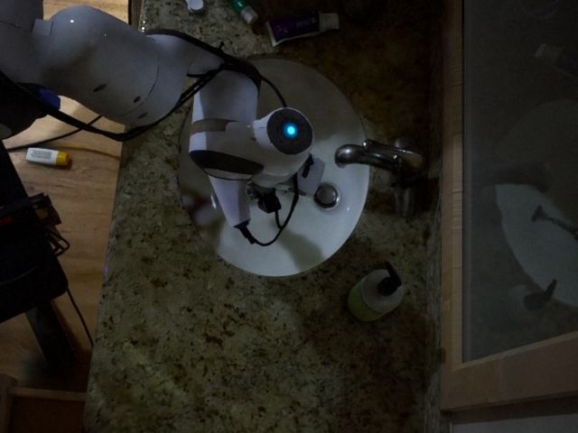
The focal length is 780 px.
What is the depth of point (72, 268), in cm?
209.8
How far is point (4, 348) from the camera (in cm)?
201.2
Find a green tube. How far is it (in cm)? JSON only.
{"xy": [244, 5], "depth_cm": 143.6}
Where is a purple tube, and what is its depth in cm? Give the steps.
Position in the image: (312, 27)
Endpoints: (269, 34), (326, 18)
Apparent span = sqrt((326 - 269)**2 + (34 - 18)**2) = 59 px
Real span ~ 11.1 cm
Distance = focal length * real span / apparent span = 780 * 11.1 / 59 = 146.7 cm
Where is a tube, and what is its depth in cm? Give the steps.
Position in the image: (41, 153)
Endpoints: (27, 153), (68, 159)
Apparent span = sqrt((68 - 27)**2 + (159 - 153)**2) = 41 px
Real span ~ 11.9 cm
Distance = focal length * real span / apparent span = 780 * 11.9 / 41 = 226.4 cm
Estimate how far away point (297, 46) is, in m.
1.456
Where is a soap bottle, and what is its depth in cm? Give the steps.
Position in the image: (363, 295)
Endpoints: (363, 278), (388, 311)
Apparent span = sqrt((388 - 363)**2 + (311 - 278)**2) = 41 px
Real span ~ 6.3 cm
Distance = focal length * real span / apparent span = 780 * 6.3 / 41 = 119.9 cm
